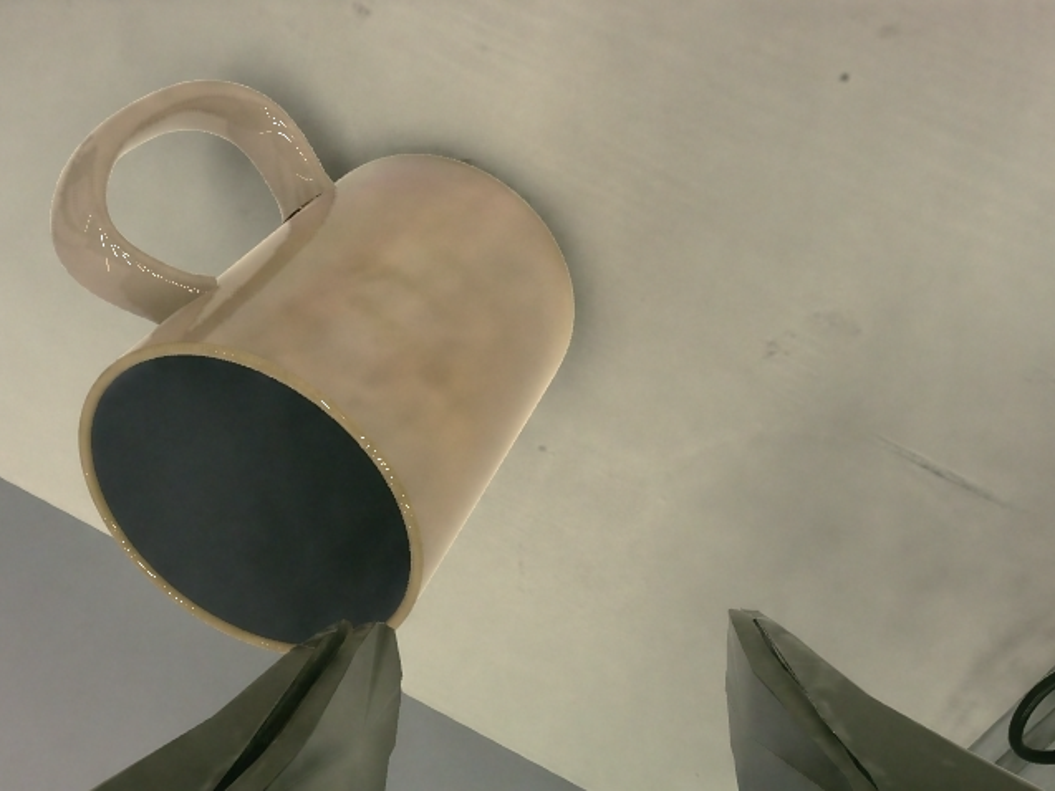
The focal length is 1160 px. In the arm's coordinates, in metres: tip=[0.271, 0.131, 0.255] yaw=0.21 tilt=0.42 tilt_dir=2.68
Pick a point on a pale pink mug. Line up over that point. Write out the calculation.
Pale pink mug: at (346, 493)
Spot straight below the gripper: (798, 69)
Error right in the picture ≈ -0.109 m
Error up in the picture ≈ -0.110 m
Picture right, in the arm's axes = (cos(yaw), sin(yaw)) = (cos(0.21), sin(0.21)) = (0.978, 0.208)
Picture up, in the arm's axes = (-sin(yaw), cos(yaw)) = (-0.208, 0.978)
Move = error right × picture right + error up × picture up = -0.109 × (0.978, 0.208) + (-0.110) × (-0.208, 0.978) = (-0.084, -0.130) m
New position = tip + move = (0.271, 0.131) + (-0.084, -0.130) = (0.187, 0.001) m
Length of the move = √((-0.084)² + (-0.130)²) = 0.155 m
Lined up already (within 0.02 m)? 0.155 ≥ 0.02, so no
